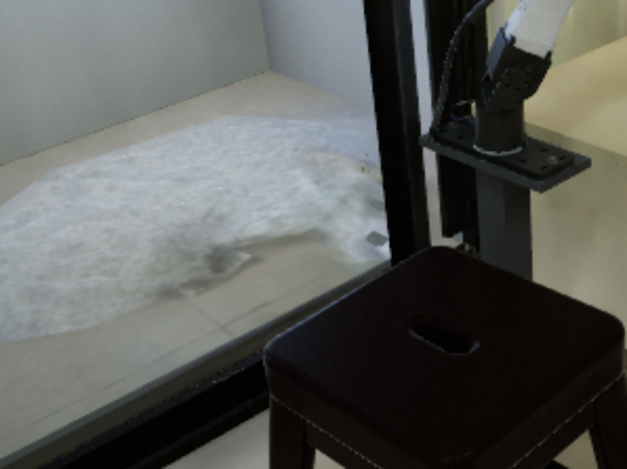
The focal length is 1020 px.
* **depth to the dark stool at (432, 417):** 90.5 centimetres
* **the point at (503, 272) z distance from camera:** 109.5 centimetres
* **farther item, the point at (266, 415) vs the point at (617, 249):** the point at (266, 415)
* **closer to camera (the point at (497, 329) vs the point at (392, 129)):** the point at (497, 329)
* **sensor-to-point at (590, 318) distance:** 100.0 centimetres
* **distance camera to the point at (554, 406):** 92.7 centimetres
